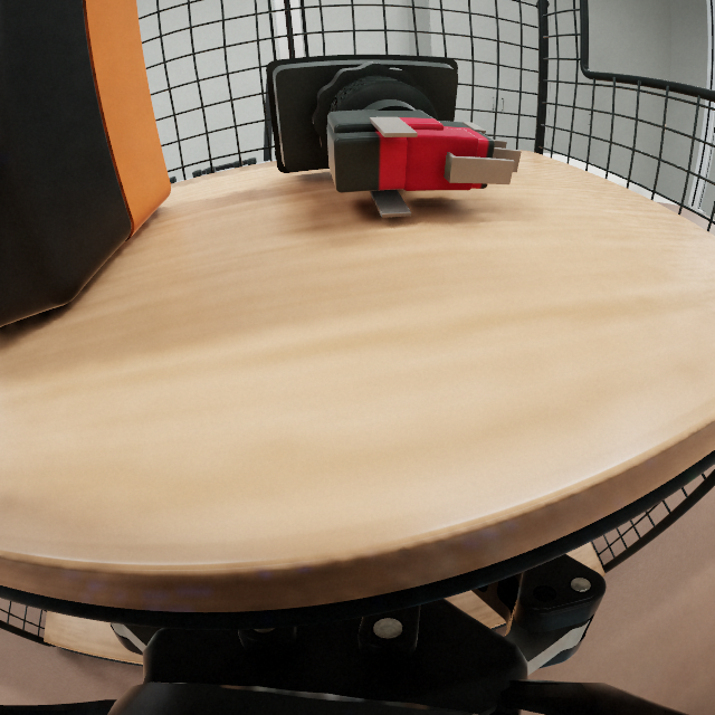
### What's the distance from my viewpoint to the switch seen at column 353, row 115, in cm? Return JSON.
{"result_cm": 6}

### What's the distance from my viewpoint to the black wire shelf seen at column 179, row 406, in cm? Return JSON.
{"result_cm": 3}

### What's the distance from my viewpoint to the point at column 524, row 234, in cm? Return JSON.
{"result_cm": 5}

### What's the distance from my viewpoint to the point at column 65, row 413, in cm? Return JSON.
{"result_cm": 3}

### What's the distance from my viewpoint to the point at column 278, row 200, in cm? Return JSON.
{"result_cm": 8}

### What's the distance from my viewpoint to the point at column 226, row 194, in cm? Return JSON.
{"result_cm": 9}

